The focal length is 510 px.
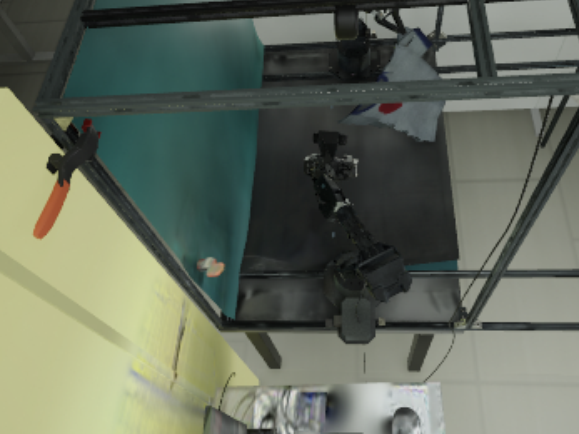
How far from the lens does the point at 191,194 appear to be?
129.1 centimetres

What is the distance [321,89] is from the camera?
2.220ft

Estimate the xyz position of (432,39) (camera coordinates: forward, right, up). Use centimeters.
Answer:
(206.7, 58.0, 71.8)

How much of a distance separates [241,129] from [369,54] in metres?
0.587

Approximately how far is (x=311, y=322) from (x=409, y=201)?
542 mm

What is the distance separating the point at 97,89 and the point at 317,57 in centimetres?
142.4

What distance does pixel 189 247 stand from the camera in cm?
127.8

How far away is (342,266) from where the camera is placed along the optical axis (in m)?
1.458

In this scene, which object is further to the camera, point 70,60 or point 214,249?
point 214,249

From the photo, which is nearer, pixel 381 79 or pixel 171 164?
pixel 171 164

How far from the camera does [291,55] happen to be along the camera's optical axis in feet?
7.062

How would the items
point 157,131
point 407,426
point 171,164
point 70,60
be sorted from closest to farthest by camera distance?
point 70,60, point 157,131, point 171,164, point 407,426

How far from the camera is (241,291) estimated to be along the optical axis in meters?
1.658

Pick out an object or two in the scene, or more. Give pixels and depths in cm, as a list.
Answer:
- computer mouse (407, 421): 138.3 cm

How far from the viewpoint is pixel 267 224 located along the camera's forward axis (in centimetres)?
176.6

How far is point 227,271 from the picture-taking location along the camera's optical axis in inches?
61.82

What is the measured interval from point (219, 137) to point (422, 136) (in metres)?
0.741

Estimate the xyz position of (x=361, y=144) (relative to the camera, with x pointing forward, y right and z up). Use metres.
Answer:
(1.881, 0.264, 0.267)
